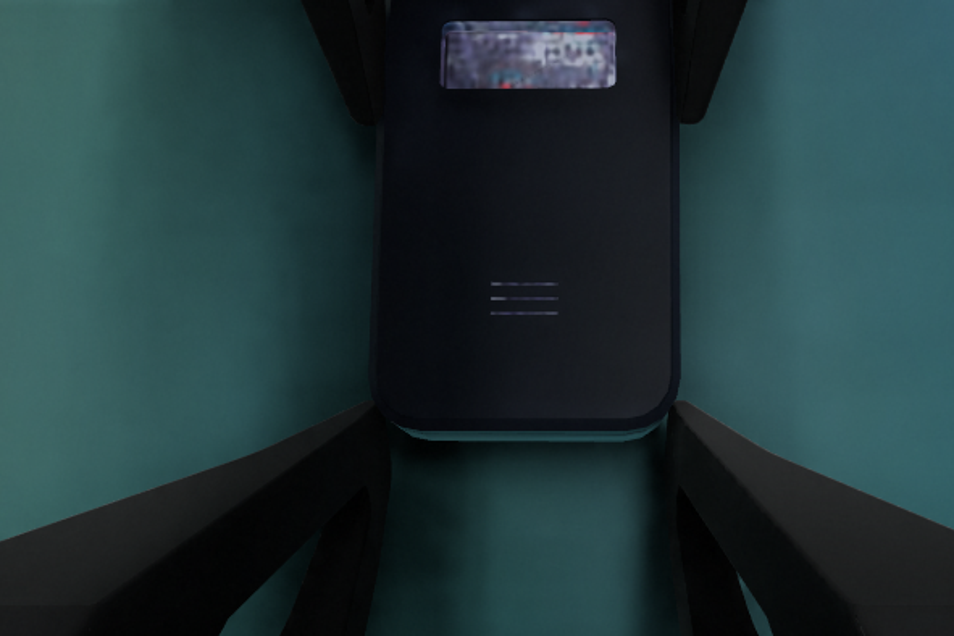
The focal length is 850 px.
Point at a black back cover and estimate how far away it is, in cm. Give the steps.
Pixel: (489, 149)
Opposite edges: (374, 217), (679, 217)
Size in pixels = 679 - 374 = 305 px
Physical size: about 4.6 cm
Distance = focal length * physical size / size in pixels = 850 * 4.6 / 305 = 12.8 cm
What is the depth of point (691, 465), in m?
0.108
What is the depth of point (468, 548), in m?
0.135
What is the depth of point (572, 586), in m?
0.134
